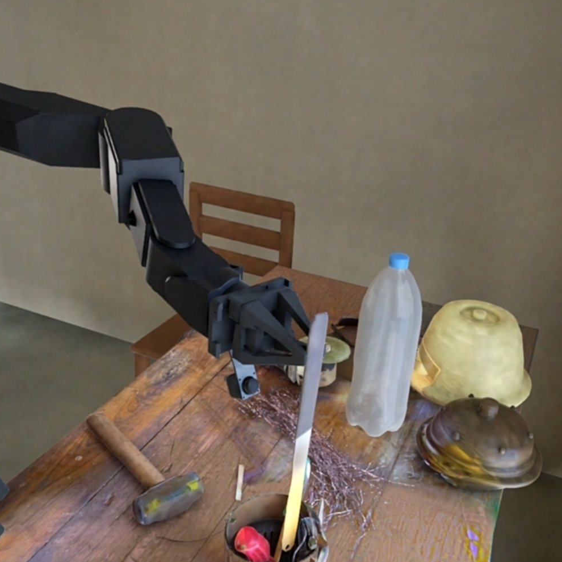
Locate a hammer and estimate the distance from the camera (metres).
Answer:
(154, 501), 0.902 metres

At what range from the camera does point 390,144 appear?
204.1cm

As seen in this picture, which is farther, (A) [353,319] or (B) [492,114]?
(B) [492,114]

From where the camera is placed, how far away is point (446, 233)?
2063 millimetres

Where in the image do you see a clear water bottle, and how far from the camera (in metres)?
(389, 377), 1.048 metres

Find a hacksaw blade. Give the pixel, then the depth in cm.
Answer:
(315,348), 61.3 cm

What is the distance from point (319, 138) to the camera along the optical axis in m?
2.141

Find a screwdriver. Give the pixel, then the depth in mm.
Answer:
(258, 549), 683 mm

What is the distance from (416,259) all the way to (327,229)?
0.331m

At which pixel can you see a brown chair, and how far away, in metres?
(209, 194), 1.997 metres

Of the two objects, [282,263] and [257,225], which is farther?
[257,225]

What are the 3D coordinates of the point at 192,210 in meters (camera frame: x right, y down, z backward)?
(-0.275, -0.218, -2.040)

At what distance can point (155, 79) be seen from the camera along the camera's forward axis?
7.671 feet

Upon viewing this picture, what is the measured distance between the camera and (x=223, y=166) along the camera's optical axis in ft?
7.689

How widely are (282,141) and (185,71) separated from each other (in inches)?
16.65

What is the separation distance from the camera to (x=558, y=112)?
5.887 ft

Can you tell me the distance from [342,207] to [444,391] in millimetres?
1109

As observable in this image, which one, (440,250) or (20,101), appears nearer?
(20,101)

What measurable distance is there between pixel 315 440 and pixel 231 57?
1.508 m

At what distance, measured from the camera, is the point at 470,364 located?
3.819 feet

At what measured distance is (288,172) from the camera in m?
2.236

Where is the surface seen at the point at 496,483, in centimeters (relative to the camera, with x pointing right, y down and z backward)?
(33.1, 31.2, -96.4)
